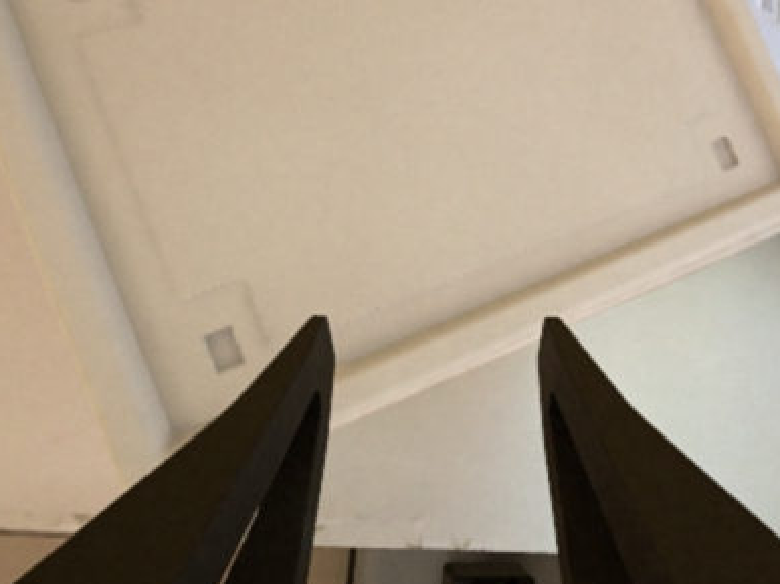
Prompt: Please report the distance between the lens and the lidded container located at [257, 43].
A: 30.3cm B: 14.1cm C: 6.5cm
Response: A

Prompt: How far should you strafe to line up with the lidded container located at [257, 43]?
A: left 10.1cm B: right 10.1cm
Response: A

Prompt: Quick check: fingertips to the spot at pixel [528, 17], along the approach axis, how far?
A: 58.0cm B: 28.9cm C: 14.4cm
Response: B

